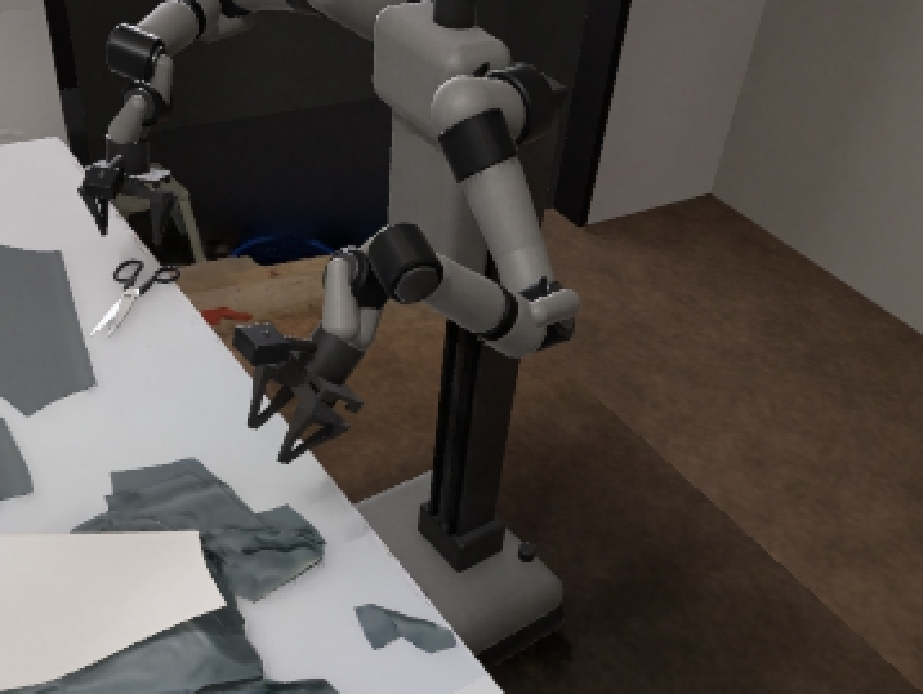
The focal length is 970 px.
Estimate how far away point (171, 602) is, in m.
1.016
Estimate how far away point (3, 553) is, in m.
1.051
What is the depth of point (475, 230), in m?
1.483
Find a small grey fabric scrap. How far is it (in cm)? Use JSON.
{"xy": [375, 630], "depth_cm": 110.8}
